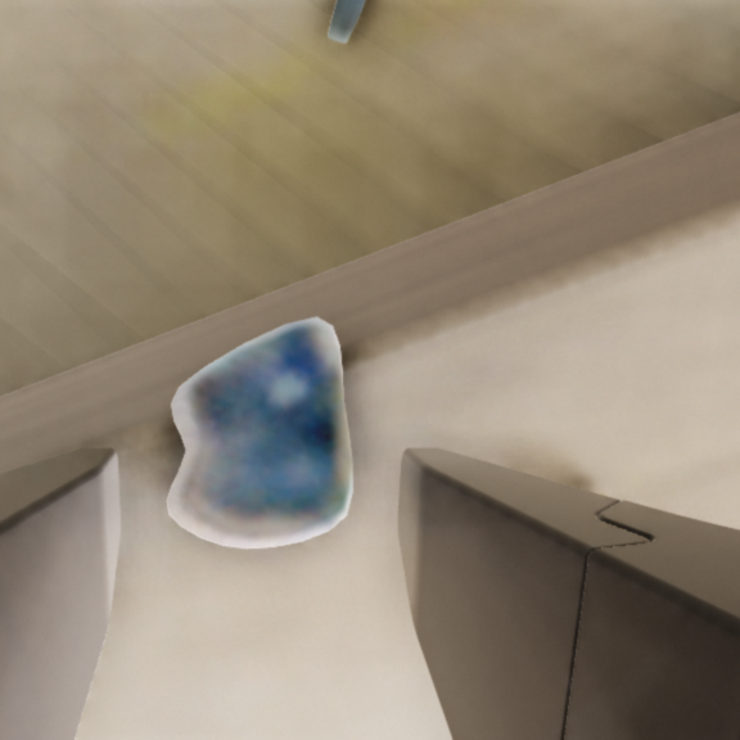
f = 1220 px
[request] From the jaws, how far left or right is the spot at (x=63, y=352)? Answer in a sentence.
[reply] The lateral shift required before the jaws line up with the spot at (x=63, y=352) is 2.6 cm left.
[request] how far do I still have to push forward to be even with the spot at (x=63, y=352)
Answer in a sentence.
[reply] The approach depth from the fingertips to the spot at (x=63, y=352) is about 3.4 cm.
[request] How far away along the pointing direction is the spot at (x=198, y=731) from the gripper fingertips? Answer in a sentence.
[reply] For the fingertips to be even with the spot at (x=198, y=731), the arm must advance 0.8 cm.
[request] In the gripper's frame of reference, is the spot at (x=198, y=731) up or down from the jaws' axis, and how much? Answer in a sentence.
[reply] In the gripper's frame, the vertical correction needed to align with the spot at (x=198, y=731) is 4.1 cm down.
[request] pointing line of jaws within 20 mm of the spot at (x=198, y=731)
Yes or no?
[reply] No.
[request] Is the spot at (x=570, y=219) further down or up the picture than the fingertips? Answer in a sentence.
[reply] The spot at (x=570, y=219) is further up in the picture.
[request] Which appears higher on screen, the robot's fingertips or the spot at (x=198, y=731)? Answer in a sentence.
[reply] In the photo, the robot's fingertips appear higher than the spot at (x=198, y=731).
